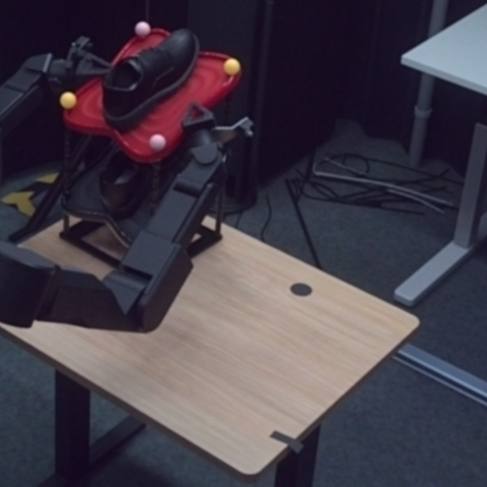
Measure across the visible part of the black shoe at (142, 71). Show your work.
Physical size: about 11.3 cm
Endpoints: (129, 55), (164, 96)
Size in the image = sqrt((164 - 129)^2 + (96 - 55)^2) = 54 px
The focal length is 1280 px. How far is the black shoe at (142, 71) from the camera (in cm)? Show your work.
Distance from the camera = focal length * physical size / size in the image = 1280 * 11.3 / 54 = 267.9 cm
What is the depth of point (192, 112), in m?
2.58
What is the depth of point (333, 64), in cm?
444.4
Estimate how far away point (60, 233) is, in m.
2.82
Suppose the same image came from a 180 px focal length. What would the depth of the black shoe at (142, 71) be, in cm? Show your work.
Distance from the camera = focal length * physical size / size in the image = 180 * 11.3 / 54 = 37.7 cm
